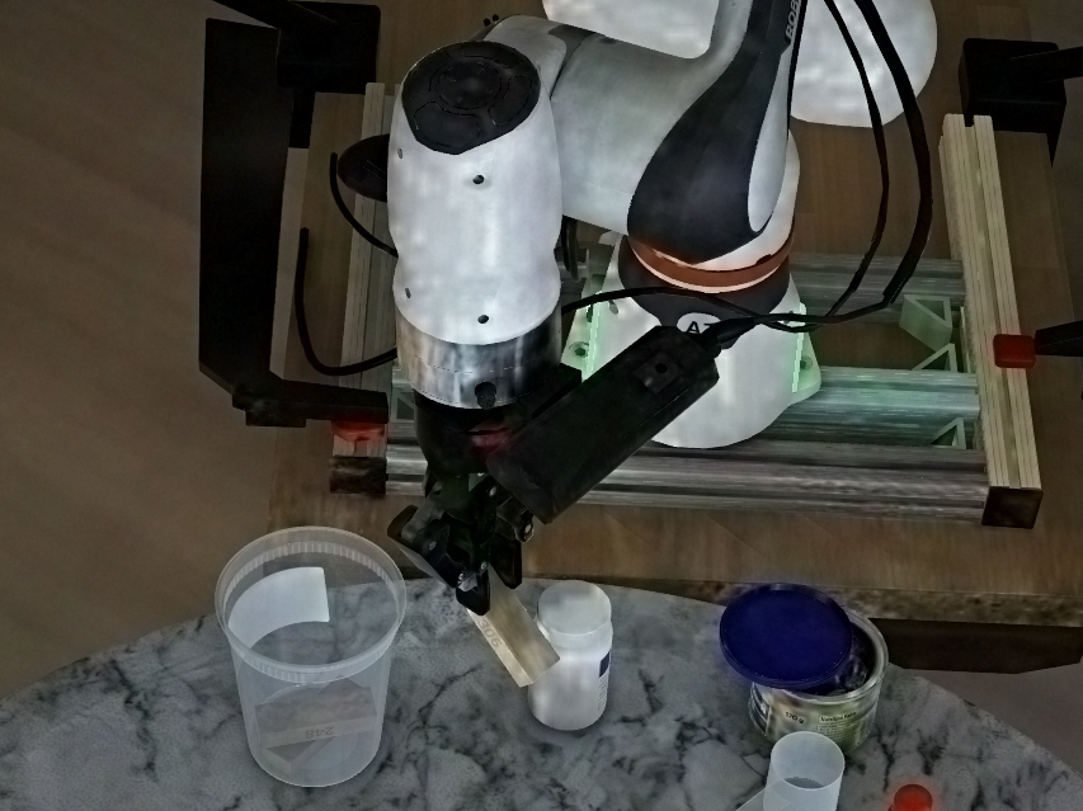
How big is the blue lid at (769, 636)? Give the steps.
Actual size ~ 8.7 cm
Edges: (718, 636), (852, 636)
Size in the image = 852 - 718 = 134 px
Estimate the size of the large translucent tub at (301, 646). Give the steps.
Actual size ~ 16.3 cm
Edges: (293, 528), (354, 775)
Size in the image = sqrt((354 - 293)**2 + (775 - 528)**2) = 254 px
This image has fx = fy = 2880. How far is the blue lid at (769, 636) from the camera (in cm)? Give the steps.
Distance = focal length * actual size / size in the image = 2880 * 8.7 / 134 = 187.0 cm
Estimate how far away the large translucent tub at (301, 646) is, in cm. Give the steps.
Distance = focal length * actual size / size in the image = 2880 * 16.3 / 254 = 184.8 cm
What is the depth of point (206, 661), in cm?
188.8
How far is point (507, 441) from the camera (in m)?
1.482
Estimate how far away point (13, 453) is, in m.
3.020
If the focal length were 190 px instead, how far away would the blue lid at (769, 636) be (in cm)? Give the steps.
Distance = focal length * actual size / size in the image = 190 * 8.7 / 134 = 12.3 cm
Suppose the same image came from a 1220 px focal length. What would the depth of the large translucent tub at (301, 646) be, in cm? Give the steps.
Distance = focal length * actual size / size in the image = 1220 * 16.3 / 254 = 78.3 cm
